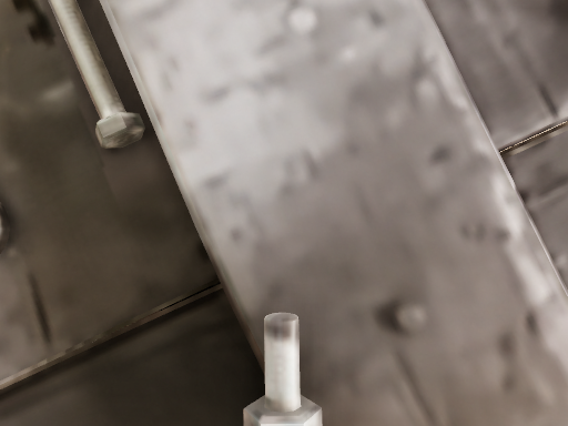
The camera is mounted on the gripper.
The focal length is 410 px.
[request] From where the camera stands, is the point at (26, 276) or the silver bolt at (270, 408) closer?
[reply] The closer one is the silver bolt at (270, 408).
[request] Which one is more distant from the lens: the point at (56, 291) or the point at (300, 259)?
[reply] My answer is the point at (56, 291).
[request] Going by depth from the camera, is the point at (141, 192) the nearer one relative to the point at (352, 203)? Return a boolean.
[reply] false
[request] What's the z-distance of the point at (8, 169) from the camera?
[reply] I'd estimate 4.4 inches.
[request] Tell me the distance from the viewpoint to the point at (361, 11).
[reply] I'd estimate 3.6 inches.
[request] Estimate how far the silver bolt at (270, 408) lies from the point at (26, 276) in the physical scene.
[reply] 3.1 inches or so.
